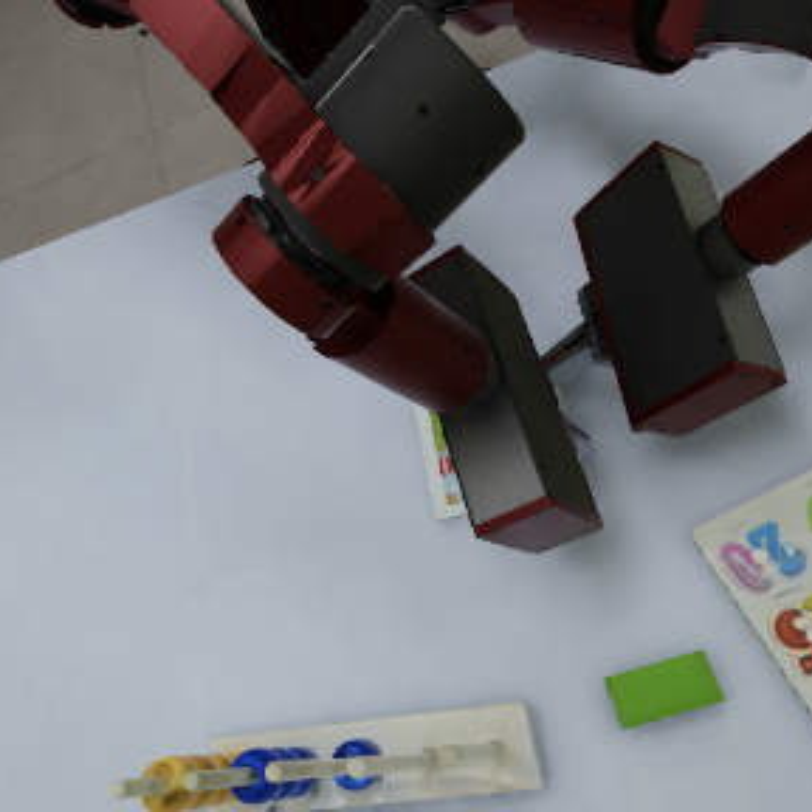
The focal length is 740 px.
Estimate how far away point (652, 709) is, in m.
0.430
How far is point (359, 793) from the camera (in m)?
0.453
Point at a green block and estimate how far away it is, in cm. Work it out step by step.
Position in the image: (647, 686)
Edges: (613, 704), (712, 675)
Span in the image = sqrt((712 - 613)^2 + (704 - 675)^2) = 103 px
Physical span ≈ 5.9 cm
Depth = focal length * physical span / span in the image = 740 * 5.9 / 103 = 42.4 cm
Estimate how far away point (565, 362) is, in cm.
49.8
